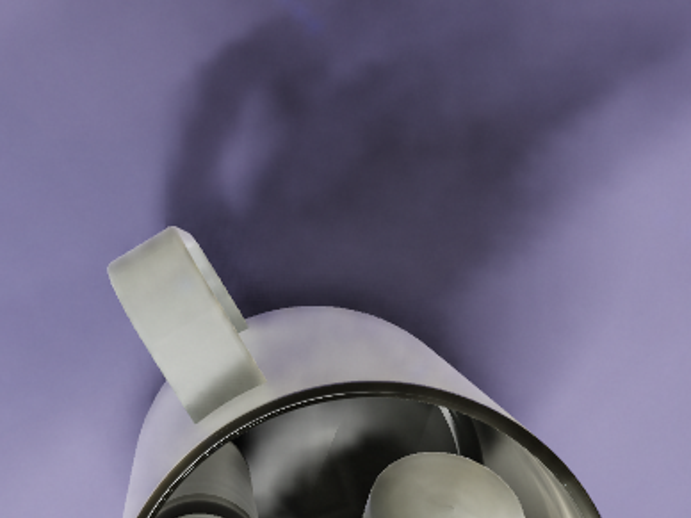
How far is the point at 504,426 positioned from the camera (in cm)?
19.3

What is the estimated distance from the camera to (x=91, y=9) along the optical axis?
0.908 feet

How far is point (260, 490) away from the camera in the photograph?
0.929 ft

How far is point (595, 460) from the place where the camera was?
300 mm

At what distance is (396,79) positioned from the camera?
0.287 metres

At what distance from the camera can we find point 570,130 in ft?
0.960

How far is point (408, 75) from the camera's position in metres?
0.287

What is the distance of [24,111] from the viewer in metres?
0.277
